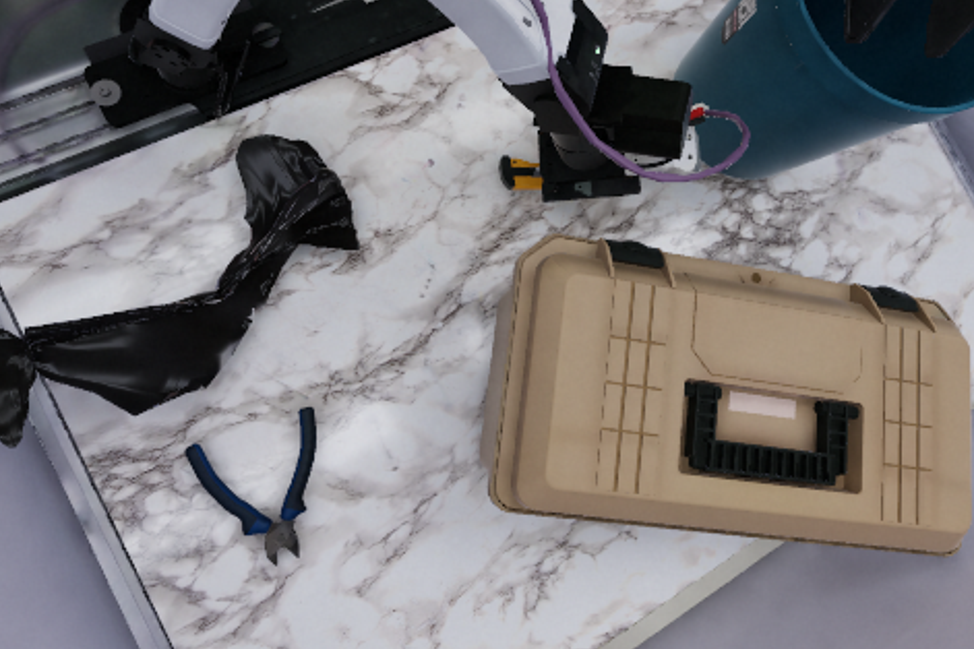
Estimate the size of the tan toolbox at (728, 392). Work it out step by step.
Actual size ≈ 43.6 cm
Opposite edges: (490, 368), (971, 417)
Size in the image = √((971 − 490)² + (417 − 368)²) = 483 px
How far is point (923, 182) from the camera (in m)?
0.88
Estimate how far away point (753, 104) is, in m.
0.66
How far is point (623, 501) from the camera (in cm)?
52.0
